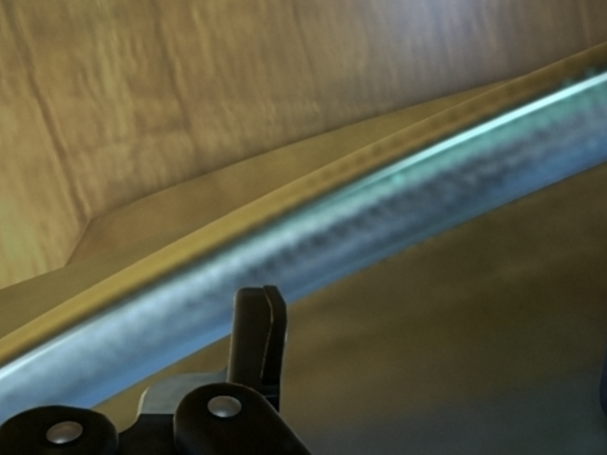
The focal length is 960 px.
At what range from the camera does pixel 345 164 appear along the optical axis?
19.7 centimetres

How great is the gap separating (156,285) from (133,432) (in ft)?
0.243

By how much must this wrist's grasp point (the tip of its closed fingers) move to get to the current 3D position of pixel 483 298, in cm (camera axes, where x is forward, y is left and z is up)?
(6.1, -2.0, 0.1)

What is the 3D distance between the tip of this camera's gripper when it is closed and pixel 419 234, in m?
0.028

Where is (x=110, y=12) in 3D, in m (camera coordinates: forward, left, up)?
(0.935, 0.188, 0.210)

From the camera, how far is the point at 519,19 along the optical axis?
0.959 m

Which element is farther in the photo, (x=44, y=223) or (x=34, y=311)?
(x=44, y=223)

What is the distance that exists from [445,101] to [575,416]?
2.544ft

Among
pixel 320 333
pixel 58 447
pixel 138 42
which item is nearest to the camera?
pixel 58 447

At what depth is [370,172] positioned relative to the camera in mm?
191

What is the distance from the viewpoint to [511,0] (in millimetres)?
953

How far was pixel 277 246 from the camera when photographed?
0.191 meters

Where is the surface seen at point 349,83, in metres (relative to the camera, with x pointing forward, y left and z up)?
(0.970, -0.046, 0.145)

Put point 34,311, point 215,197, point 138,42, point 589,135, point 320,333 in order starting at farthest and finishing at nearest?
point 138,42
point 215,197
point 34,311
point 320,333
point 589,135

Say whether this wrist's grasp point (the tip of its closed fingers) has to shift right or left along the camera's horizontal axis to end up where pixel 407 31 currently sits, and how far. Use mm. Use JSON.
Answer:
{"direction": "right", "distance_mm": 80}

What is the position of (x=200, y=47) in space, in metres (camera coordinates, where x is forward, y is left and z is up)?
(0.950, 0.102, 0.178)

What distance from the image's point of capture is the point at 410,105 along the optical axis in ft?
3.215

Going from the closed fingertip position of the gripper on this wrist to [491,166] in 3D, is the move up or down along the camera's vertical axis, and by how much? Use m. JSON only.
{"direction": "up", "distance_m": 0.030}

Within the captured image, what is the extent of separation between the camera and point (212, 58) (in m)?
0.954

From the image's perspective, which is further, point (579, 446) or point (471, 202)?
point (471, 202)

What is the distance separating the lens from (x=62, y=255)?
1008 millimetres

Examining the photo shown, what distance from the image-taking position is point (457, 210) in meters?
0.191

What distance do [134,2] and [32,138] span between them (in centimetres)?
17.3

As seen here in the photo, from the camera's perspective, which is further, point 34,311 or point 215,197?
point 215,197

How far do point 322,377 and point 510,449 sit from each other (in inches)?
2.29

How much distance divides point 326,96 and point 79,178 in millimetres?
266

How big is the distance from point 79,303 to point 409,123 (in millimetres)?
708
